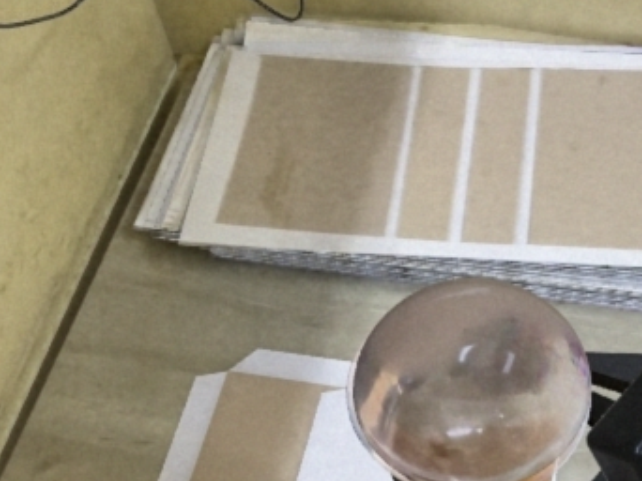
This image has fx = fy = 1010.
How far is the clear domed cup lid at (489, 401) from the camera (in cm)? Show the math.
Real size ≈ 8.5 cm
Edges: (373, 324), (570, 455)
Size in the image = √((570 − 373)² + (455 − 324)²) = 237 px
Depth = focal length × real size ÷ size in the image = 1010 × 8.5 ÷ 237 = 36.2 cm
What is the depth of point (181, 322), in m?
0.788
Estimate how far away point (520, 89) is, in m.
0.812
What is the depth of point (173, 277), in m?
0.811
